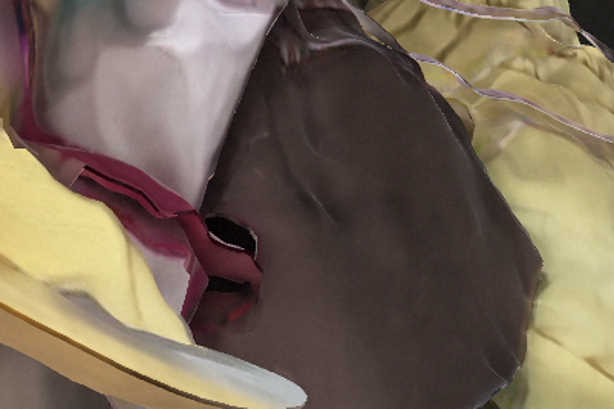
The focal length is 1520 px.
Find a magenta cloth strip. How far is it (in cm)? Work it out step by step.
Pixel: (63, 166)
Edges: (49, 144), (261, 276)
Apparent span = sqrt((261 - 49)^2 + (276 - 144)^2) = 250 px
Actual span ≈ 9.3 cm
Distance = focal length * actual span / apparent span = 1520 * 9.3 / 250 = 56.5 cm
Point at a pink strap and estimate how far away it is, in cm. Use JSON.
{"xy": [475, 9], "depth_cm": 76.4}
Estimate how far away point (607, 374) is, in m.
0.70
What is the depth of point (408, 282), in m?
0.63
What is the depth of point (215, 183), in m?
0.60
